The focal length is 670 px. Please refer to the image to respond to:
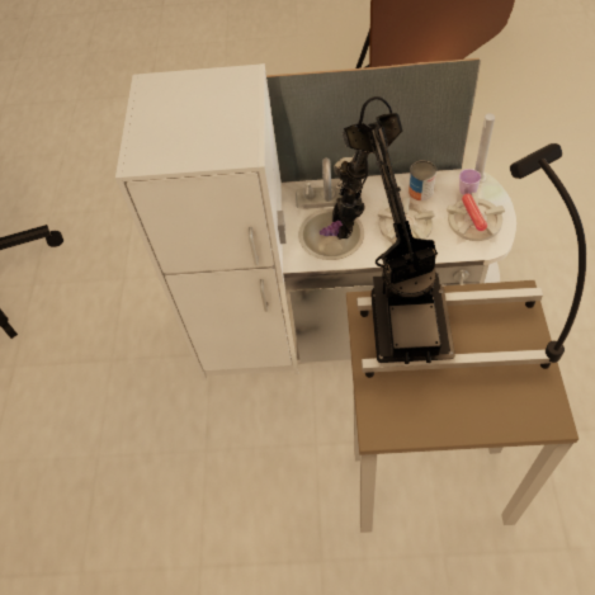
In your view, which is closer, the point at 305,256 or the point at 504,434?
the point at 504,434

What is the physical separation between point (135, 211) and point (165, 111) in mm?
218

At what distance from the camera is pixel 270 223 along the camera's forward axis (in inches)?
55.66

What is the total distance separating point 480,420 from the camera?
124.9 centimetres

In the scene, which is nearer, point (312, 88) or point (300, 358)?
point (312, 88)

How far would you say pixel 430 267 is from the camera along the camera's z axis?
1.272 meters

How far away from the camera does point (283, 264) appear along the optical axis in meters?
1.605

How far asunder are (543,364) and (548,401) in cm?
7.2

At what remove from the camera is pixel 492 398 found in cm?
127.0

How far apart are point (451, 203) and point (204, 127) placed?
66.5 cm

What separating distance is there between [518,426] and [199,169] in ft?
2.523

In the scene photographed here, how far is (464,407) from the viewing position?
1.265 m

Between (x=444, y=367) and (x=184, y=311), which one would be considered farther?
(x=184, y=311)

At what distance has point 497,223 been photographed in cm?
161.1

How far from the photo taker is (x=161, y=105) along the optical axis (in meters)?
1.391

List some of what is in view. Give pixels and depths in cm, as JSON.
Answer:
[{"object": "red hot dog", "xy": [470, 202], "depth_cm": 160.9}, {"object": "fridge door", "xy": [220, 313], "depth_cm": 170.5}, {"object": "freezer door", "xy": [207, 206], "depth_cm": 136.1}]

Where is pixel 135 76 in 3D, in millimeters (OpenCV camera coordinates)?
(-354, -480, 1451)

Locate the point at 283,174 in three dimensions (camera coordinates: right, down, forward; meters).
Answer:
(-0.038, -0.334, 1.809)
